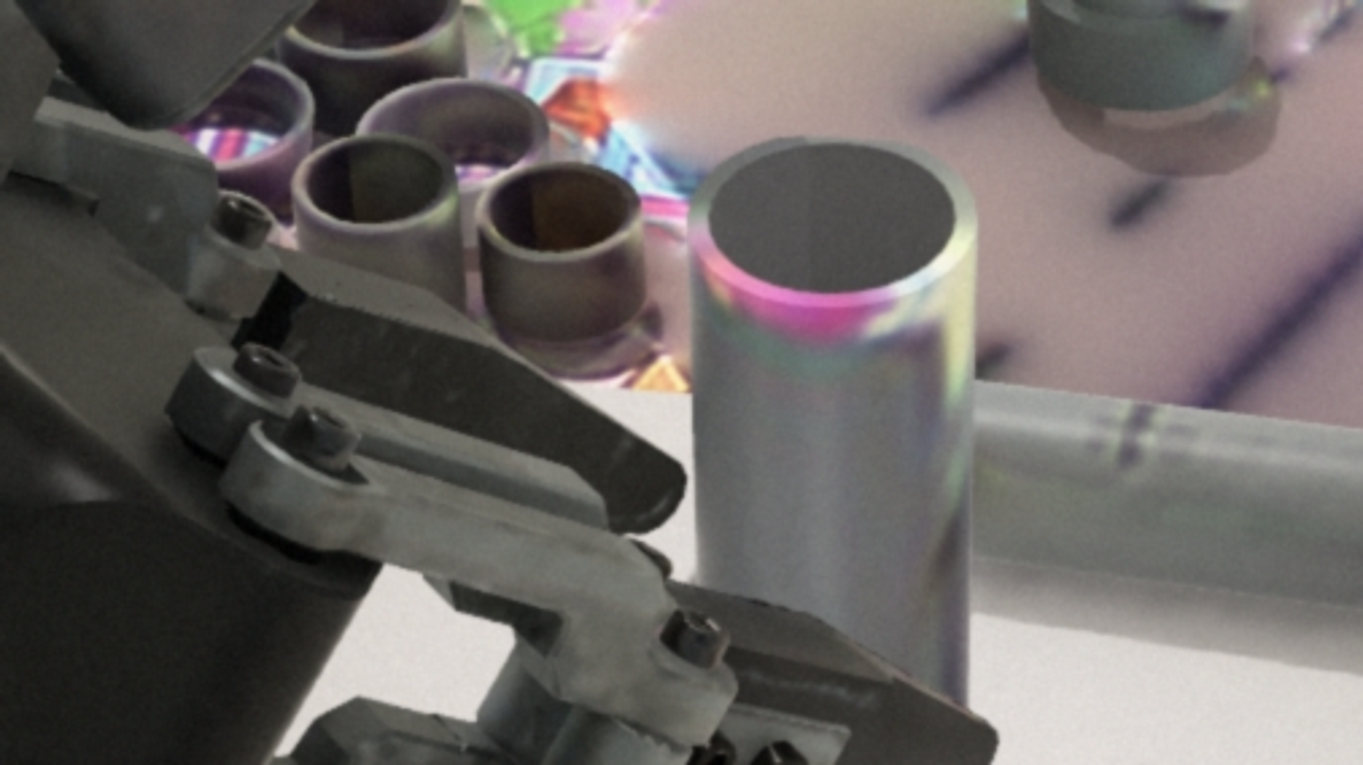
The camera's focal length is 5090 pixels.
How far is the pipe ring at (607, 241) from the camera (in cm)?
65.2
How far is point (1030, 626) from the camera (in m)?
0.598
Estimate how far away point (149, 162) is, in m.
0.438
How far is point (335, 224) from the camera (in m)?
0.629
